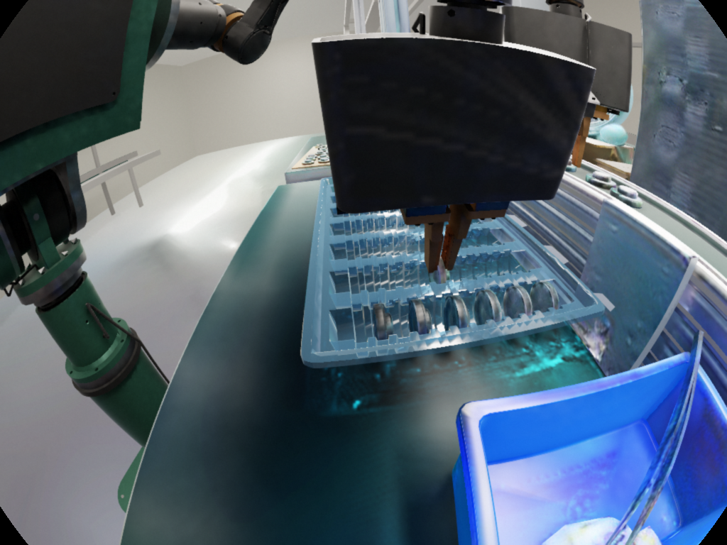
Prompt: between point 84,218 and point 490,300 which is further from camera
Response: point 84,218

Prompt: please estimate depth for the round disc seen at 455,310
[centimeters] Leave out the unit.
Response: 18.4

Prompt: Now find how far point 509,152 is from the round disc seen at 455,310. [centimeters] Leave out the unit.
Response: 10.1

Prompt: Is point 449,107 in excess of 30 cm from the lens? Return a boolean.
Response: false

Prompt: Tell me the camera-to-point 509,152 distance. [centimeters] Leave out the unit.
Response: 13.1

